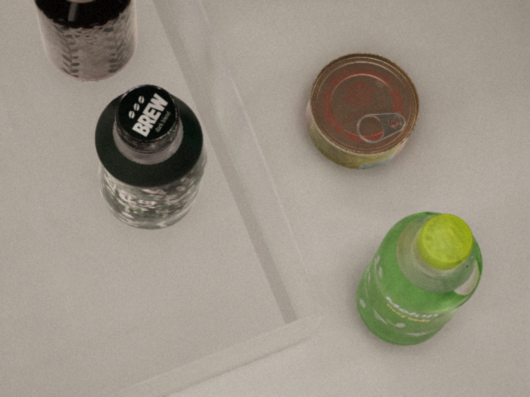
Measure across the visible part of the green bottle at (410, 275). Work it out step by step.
Real size ≈ 6.0 cm
Edge pixels: (376, 251), (458, 310)
Apparent size = √((458 - 376)² + (310 - 251)²) = 101 px
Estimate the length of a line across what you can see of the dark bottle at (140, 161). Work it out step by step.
Real size ≈ 6.7 cm
Edge pixels: (100, 161), (206, 161)
Apparent size = 206 - 100 = 106 px
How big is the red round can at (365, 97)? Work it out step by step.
Real size ≈ 8.1 cm
Edge pixels: (348, 167), (376, 54)
Apparent size = √((376 - 348)² + (167 - 54)²) = 116 px
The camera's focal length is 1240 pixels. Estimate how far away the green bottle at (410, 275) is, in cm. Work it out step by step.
Distance from the camera = focal length × real size / apparent size = 1240 × 6.0 / 101 = 73.7 cm
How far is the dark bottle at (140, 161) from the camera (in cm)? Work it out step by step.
Distance from the camera = focal length × real size / apparent size = 1240 × 6.7 / 106 = 78.4 cm
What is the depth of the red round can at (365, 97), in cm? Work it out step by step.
Distance from the camera = focal length × real size / apparent size = 1240 × 8.1 / 116 = 86.6 cm
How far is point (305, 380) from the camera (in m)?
0.810
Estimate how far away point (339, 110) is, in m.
0.840
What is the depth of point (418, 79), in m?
0.883
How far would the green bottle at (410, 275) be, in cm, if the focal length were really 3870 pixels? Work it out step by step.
Distance from the camera = focal length × real size / apparent size = 3870 × 6.0 / 101 = 229.9 cm
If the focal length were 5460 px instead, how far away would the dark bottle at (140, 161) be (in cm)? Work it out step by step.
Distance from the camera = focal length × real size / apparent size = 5460 × 6.7 / 106 = 345.1 cm
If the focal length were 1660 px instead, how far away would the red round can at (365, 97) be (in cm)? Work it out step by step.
Distance from the camera = focal length × real size / apparent size = 1660 × 8.1 / 116 = 115.9 cm
